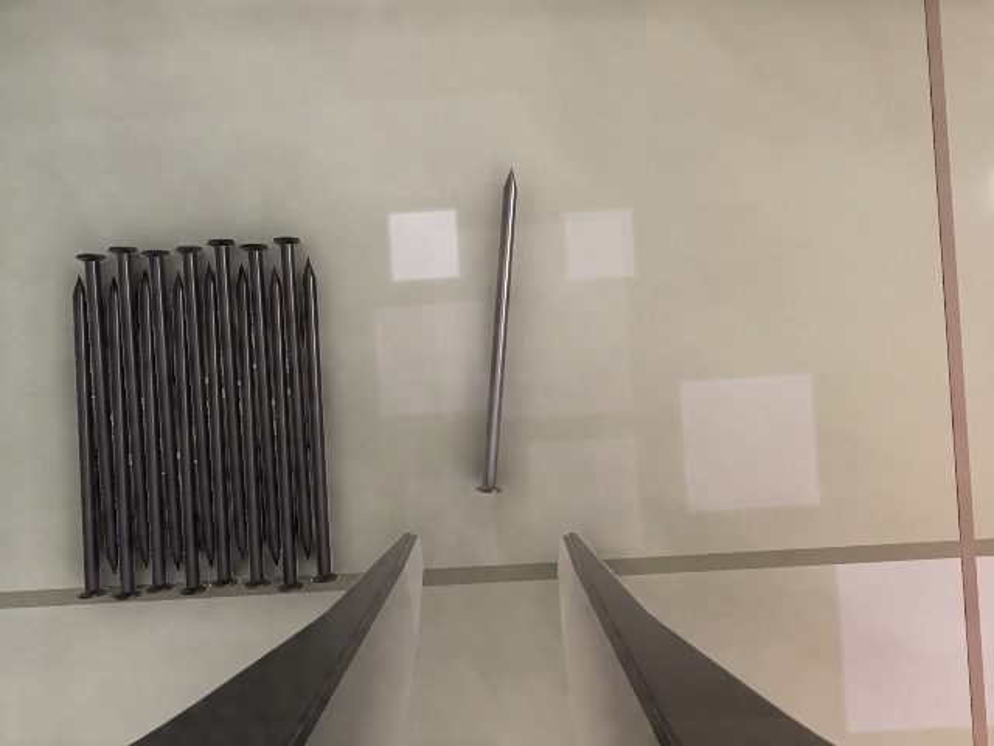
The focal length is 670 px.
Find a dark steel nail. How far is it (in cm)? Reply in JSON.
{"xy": [309, 283], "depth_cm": 15.4}
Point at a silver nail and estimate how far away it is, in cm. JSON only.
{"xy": [503, 250], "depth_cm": 15.2}
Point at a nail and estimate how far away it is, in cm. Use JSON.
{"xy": [227, 334], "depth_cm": 15.3}
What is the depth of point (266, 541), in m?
0.157
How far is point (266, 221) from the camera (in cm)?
15.8
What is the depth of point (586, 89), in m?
0.156
